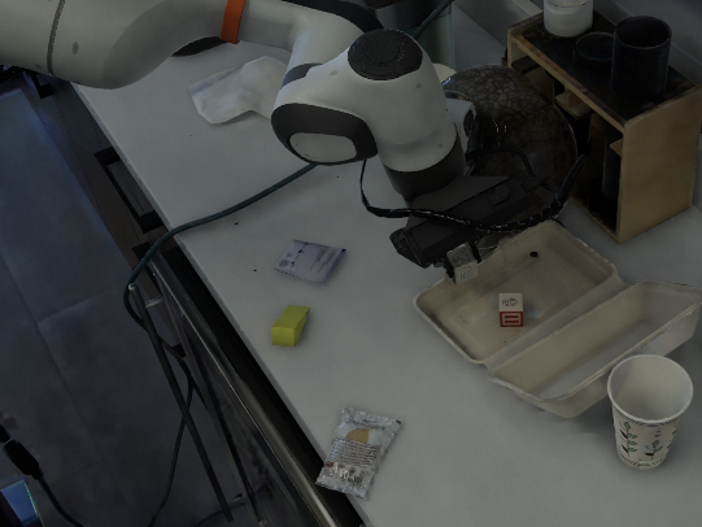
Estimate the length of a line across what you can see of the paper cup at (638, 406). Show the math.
True size ≈ 8.3 cm
Edges: (608, 393), (678, 425)
Size in the image = √((678 - 608)² + (425 - 393)²) = 77 px
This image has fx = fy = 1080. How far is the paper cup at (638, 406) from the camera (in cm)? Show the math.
Depth = focal length · true size / size in the image = 1080 · 8.3 / 77 = 116.4 cm
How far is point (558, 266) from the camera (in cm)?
141.0
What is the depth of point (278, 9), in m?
1.13
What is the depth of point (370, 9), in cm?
146.0
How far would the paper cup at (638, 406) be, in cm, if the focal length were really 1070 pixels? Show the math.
Depth = focal length · true size / size in the image = 1070 · 8.3 / 77 = 115.3 cm
